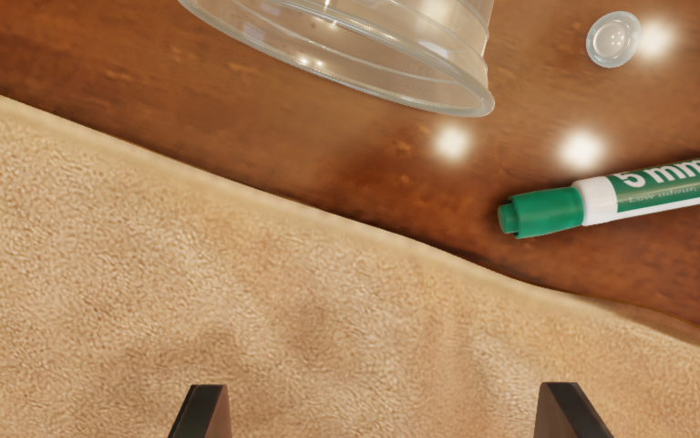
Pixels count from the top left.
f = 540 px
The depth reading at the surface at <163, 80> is 20 cm.
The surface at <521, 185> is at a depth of 21 cm.
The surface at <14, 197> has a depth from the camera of 21 cm.
